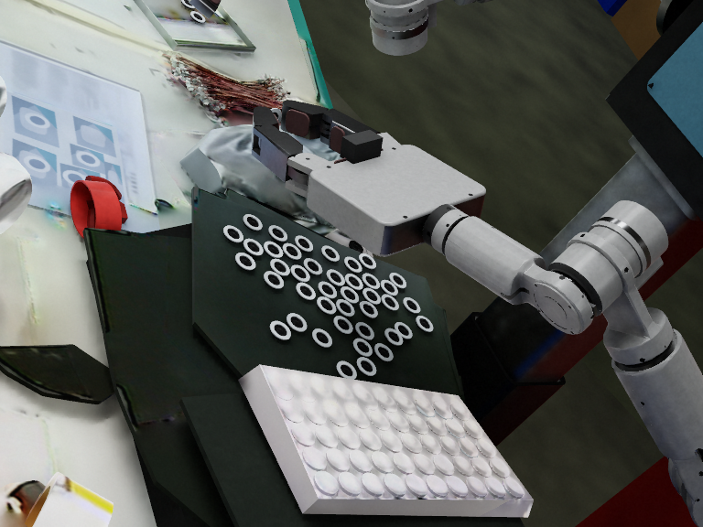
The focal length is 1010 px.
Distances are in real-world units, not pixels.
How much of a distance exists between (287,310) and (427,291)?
0.270 meters

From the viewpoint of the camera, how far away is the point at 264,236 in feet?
4.153

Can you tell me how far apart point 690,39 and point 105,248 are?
785 millimetres

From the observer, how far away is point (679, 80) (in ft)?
4.329

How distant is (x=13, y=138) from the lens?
122.2 cm

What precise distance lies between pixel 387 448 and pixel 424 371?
239mm

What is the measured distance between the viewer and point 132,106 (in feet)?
4.626

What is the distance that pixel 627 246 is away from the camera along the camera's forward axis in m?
0.940

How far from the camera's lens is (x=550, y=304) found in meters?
0.943

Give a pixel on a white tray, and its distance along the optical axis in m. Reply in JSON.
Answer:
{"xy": [336, 435], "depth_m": 1.002}

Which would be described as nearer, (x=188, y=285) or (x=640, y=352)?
(x=640, y=352)

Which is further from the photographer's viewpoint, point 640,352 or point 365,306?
point 365,306

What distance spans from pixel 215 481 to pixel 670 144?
763mm

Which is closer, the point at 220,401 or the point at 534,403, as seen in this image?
the point at 220,401

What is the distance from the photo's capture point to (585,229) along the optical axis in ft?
4.725

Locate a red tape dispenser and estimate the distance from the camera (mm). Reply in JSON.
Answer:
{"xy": [105, 209], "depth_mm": 1151}

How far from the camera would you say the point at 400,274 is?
1384 mm

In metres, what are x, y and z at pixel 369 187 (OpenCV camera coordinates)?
(0.018, -0.079, 1.050)

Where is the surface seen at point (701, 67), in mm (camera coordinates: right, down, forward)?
(448, -251, 1298)
